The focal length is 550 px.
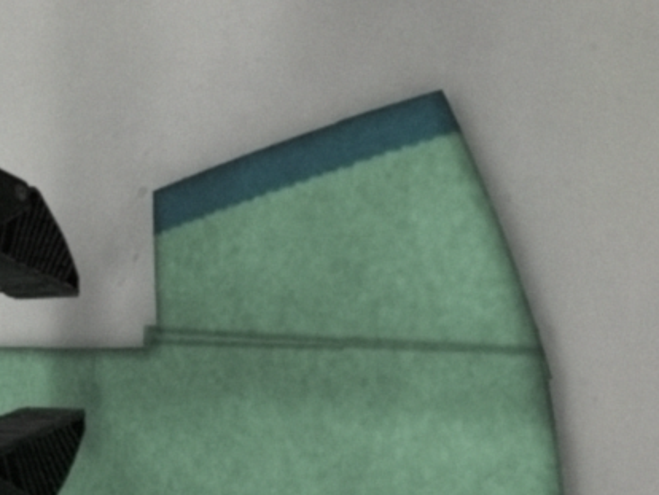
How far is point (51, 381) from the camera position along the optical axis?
0.192 meters

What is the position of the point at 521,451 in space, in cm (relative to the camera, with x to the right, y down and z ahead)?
(4.7, 4.6, 11.8)

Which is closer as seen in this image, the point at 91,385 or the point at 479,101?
the point at 479,101

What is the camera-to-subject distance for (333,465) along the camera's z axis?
137 millimetres

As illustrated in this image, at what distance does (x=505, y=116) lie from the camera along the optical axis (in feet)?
0.451

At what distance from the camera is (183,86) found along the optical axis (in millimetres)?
189

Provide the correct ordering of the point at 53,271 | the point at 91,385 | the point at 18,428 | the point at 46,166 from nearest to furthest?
the point at 18,428, the point at 53,271, the point at 91,385, the point at 46,166

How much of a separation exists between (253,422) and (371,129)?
0.089 metres

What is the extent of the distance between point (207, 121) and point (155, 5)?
0.226 ft

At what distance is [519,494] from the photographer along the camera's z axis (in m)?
0.116

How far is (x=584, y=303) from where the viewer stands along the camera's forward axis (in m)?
0.122

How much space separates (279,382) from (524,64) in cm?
11.1

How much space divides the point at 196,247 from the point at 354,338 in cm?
6.0

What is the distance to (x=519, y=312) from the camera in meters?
0.124

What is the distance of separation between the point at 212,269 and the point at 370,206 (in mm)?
53

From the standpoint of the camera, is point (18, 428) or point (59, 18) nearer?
point (18, 428)

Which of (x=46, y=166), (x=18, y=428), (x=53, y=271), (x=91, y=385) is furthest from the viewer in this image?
(x=46, y=166)

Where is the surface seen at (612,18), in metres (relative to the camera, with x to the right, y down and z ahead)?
(0.077, -0.064, 0.128)

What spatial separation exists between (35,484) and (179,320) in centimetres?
6.8

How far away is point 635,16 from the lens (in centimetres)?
12.5

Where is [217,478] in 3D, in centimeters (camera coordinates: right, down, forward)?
(-3.3, 7.0, 15.2)

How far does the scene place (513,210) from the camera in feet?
0.437

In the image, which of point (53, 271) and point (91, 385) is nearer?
point (53, 271)
